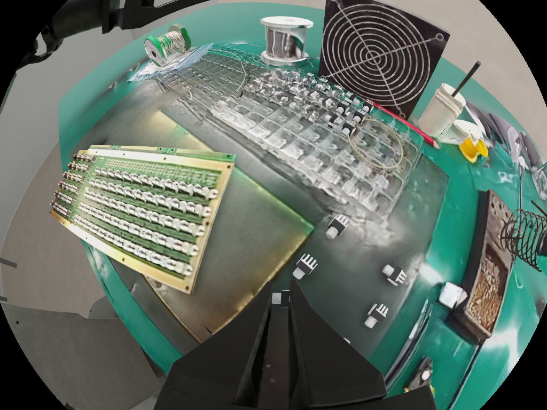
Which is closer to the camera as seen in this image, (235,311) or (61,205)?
(235,311)

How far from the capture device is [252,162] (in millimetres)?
162

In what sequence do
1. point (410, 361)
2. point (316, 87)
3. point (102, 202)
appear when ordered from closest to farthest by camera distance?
point (410, 361) → point (102, 202) → point (316, 87)

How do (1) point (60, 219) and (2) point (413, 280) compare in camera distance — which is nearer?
(2) point (413, 280)

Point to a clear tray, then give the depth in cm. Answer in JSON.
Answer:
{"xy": [223, 73], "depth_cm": 22.1}

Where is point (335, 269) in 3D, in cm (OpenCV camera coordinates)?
(4.1, 4.3, 12.5)

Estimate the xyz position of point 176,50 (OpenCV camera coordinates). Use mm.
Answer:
(-174, -275, 253)

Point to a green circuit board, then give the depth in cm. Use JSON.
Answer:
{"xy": [165, 222], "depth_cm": 12.4}

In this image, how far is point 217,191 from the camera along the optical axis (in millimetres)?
143

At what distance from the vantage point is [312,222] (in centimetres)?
13.9

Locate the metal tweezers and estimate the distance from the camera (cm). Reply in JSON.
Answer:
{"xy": [395, 368], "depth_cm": 8.8}

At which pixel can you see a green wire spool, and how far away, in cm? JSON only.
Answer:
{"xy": [178, 39], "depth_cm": 23.6}

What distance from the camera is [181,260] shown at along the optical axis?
0.406ft

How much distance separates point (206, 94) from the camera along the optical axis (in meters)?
0.204

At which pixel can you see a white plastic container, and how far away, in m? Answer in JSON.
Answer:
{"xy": [436, 112], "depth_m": 0.146}

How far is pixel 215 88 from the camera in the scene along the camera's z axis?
0.208 m

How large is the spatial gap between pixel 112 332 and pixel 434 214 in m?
0.483

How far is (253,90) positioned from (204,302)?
21.5 cm

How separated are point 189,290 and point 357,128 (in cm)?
19.4

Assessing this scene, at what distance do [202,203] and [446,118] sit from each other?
9.86 inches

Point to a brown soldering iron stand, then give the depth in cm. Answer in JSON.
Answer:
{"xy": [493, 241], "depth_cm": 10.7}

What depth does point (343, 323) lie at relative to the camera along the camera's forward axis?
11.0 centimetres

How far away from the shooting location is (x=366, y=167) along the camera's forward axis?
0.154 m
